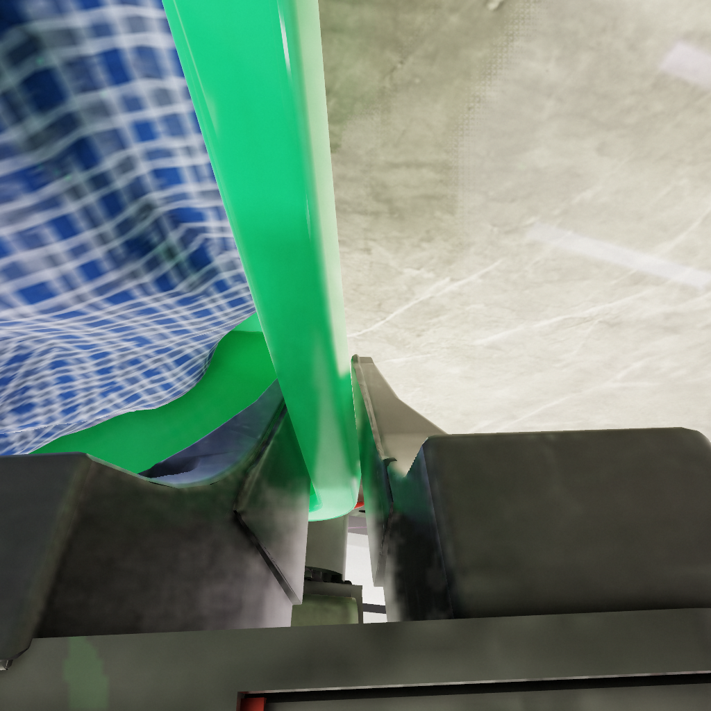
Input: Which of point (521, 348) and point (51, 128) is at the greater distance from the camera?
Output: point (521, 348)
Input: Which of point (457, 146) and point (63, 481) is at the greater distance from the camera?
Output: point (457, 146)
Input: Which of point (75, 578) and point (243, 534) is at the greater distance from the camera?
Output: point (243, 534)
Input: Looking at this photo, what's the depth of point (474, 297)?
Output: 9.5 in
